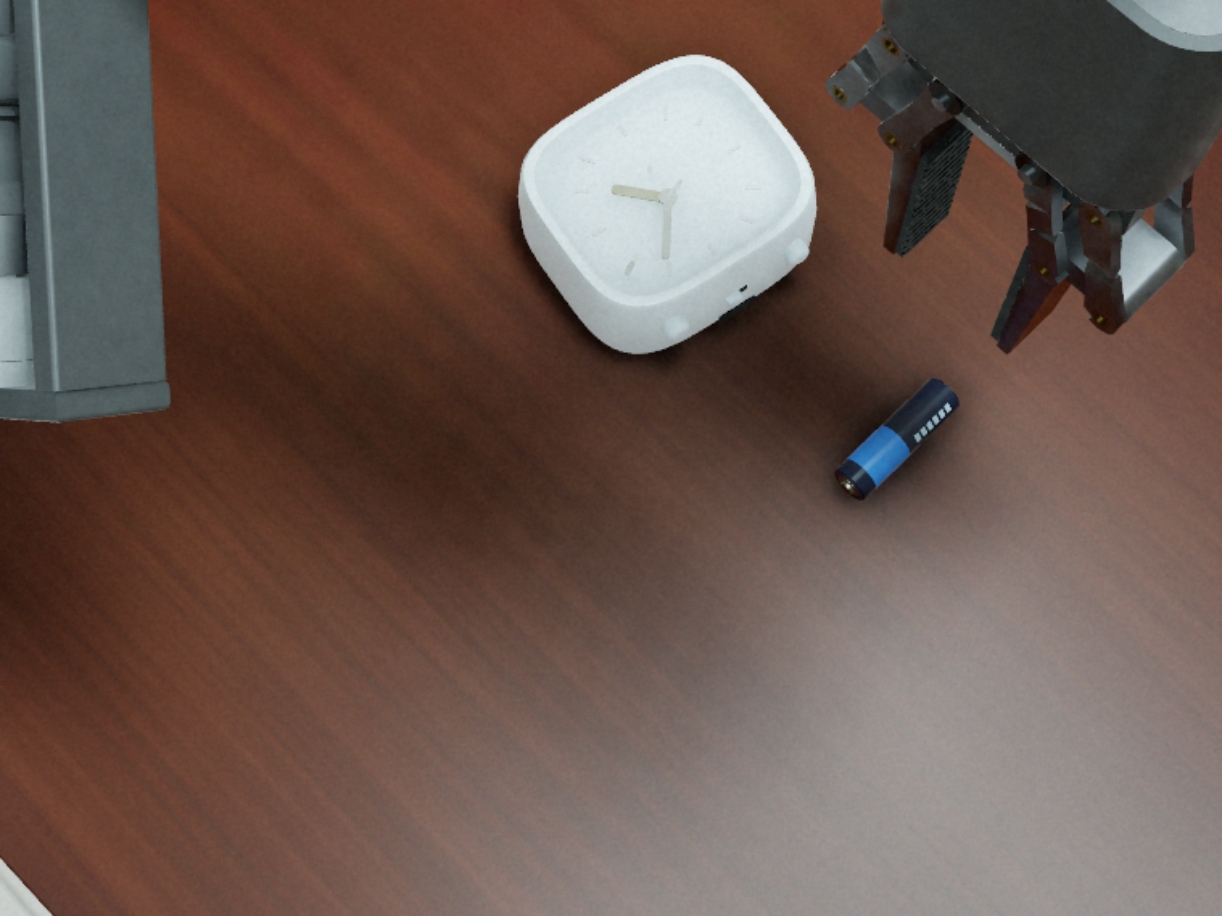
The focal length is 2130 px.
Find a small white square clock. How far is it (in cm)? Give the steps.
Location: (617, 216)
Edge pixels: (552, 281), (783, 127)
Apparent size = sqrt((783 - 552)**2 + (281 - 127)**2) = 278 px
Physical size ~ 9.6 cm
Distance from the camera = focal length * physical size / apparent size = 2130 * 9.6 / 278 = 73.6 cm
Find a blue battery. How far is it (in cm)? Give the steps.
Location: (858, 486)
Edge pixels: (843, 490), (949, 387)
Apparent size = sqrt((949 - 843)**2 + (490 - 387)**2) = 148 px
Physical size ~ 5.1 cm
Distance from the camera = focal length * physical size / apparent size = 2130 * 5.1 / 148 = 73.4 cm
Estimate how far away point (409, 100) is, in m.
0.785
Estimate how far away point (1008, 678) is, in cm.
70.5
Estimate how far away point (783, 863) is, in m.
0.685
